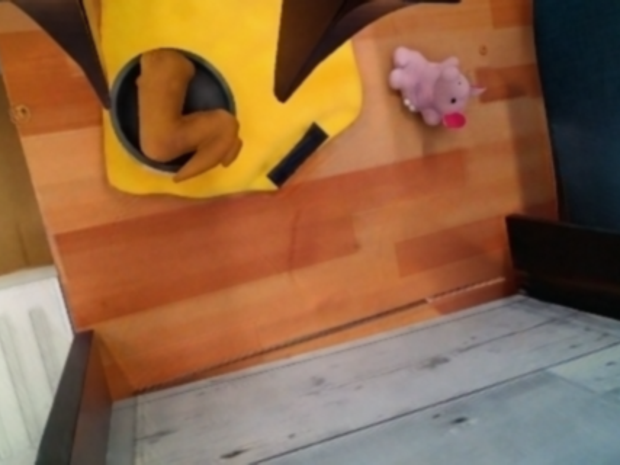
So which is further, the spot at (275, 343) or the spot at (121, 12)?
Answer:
the spot at (275, 343)
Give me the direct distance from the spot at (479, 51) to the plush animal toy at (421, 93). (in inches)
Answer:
about 3.1 inches
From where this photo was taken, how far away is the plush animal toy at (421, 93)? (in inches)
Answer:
about 14.6 inches
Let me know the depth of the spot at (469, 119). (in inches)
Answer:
about 16.0 inches
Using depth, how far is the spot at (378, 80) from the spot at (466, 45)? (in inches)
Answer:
about 3.4 inches
